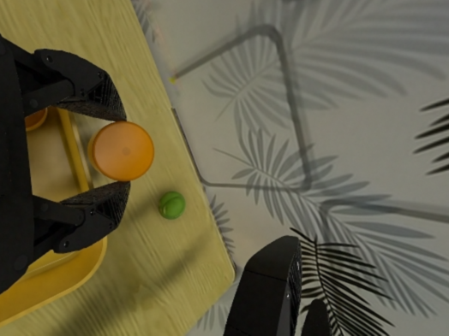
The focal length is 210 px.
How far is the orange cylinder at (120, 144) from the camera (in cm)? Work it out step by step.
Actual size ≈ 5.2 cm
Edges: (120, 121), (120, 181)
Size in the image = 181 - 121 = 60 px
Depth = focal length * actual size / size in the image = 210 * 5.2 / 60 = 18.2 cm
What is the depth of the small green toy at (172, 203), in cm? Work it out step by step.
Actual size ≈ 4.6 cm
Edges: (161, 215), (182, 195)
Size in the image = sqrt((182 - 161)^2 + (215 - 195)^2) = 29 px
Depth = focal length * actual size / size in the image = 210 * 4.6 / 29 = 33.3 cm
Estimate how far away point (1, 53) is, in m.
0.062
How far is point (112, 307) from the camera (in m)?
0.312
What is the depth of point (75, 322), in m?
0.285
